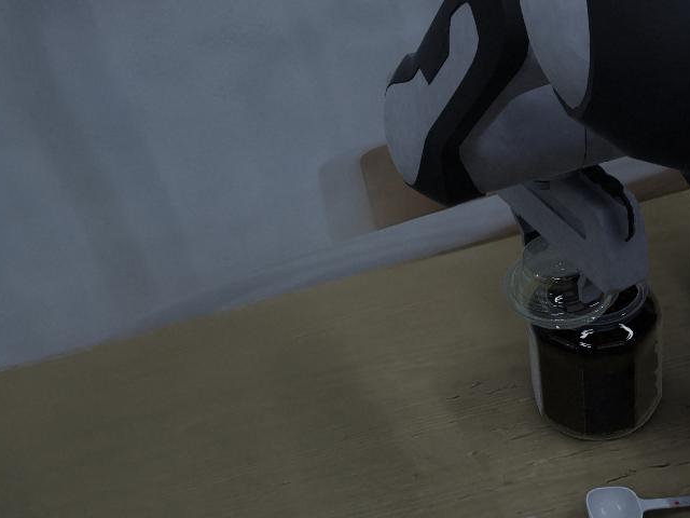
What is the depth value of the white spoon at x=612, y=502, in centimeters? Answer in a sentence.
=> In this image, the depth of the white spoon at x=612, y=502 is roughly 98.6 cm.
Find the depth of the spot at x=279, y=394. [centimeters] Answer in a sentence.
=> From the lens, the spot at x=279, y=394 is about 116.7 cm away.
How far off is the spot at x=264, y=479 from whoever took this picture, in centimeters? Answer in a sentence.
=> From the lens, the spot at x=264, y=479 is about 108.0 cm away.
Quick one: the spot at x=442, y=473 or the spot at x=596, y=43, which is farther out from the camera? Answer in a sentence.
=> From the camera's viewpoint, the farther of the spot at x=596, y=43 and the spot at x=442, y=473 is the spot at x=442, y=473.
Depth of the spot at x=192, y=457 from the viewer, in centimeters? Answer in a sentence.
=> Measured from the camera, the spot at x=192, y=457 is 111.8 cm away.
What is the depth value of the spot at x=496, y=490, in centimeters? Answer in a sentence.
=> The camera sees the spot at x=496, y=490 at a depth of 102.6 cm.
